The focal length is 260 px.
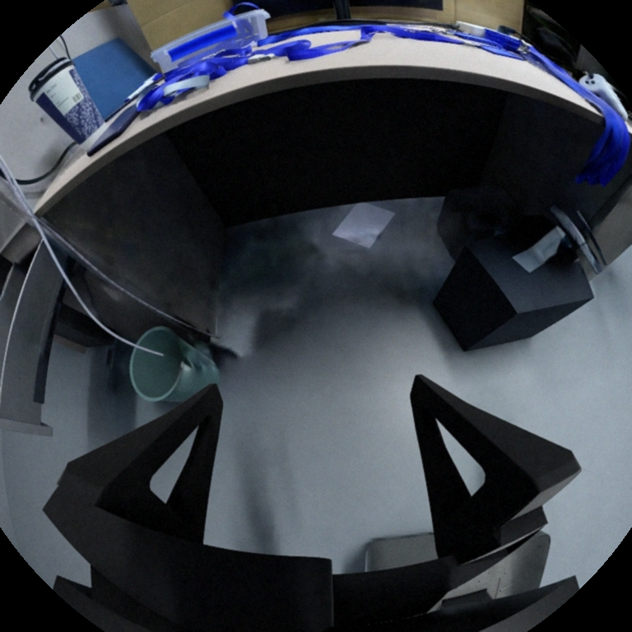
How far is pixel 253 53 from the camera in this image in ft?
0.78

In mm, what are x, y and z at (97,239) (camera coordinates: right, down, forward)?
(-466, -164, 405)

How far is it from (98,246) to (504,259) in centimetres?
90.6

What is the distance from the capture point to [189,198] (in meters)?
0.80

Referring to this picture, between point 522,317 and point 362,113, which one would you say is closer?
point 522,317

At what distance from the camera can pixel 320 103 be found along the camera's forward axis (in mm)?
616

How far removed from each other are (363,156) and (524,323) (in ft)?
2.50

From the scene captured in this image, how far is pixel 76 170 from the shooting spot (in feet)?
0.76

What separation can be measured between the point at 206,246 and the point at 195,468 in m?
0.97

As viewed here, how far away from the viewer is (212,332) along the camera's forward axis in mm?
905

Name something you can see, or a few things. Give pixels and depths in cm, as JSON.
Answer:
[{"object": "dark phone", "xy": [118, 127], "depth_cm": 22.2}, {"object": "dark grey case", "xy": [479, 285], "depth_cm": 54.3}, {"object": "blue printed drink cup", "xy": [90, 127], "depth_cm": 23.6}]

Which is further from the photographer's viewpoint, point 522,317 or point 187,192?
point 187,192

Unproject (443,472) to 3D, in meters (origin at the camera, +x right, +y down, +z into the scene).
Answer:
(0.050, 0.061, 0.081)

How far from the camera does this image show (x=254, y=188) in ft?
3.05

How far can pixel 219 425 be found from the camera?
0.353 feet

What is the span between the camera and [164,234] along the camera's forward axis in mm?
660

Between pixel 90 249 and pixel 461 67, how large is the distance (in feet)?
2.23

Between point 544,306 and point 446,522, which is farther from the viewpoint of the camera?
point 544,306
